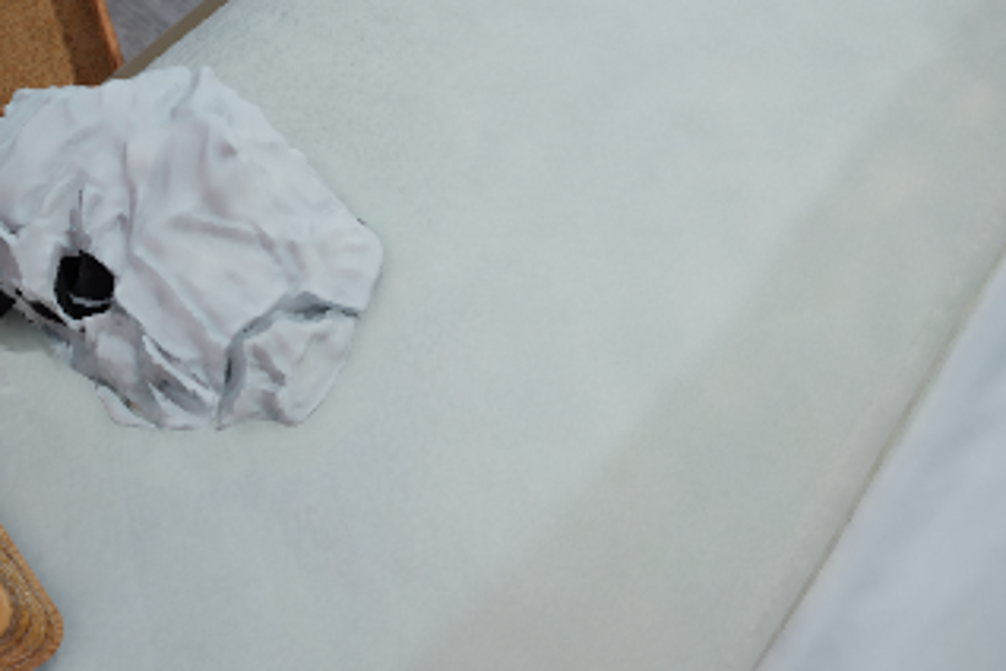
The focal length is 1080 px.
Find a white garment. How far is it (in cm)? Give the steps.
Location: (283, 362)
Opposite edges: (278, 422), (297, 310)
Size in the image = √((297 − 278)² + (422 − 310)²) = 114 px
Physical size ≈ 11.4 cm
Distance = focal length × physical size ÷ size in the image = 1080 × 11.4 ÷ 114 = 108.0 cm
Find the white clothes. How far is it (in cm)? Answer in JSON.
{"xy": [169, 147], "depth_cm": 97.1}
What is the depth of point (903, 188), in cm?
121.0
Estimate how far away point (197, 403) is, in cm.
100.8
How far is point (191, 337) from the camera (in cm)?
99.7
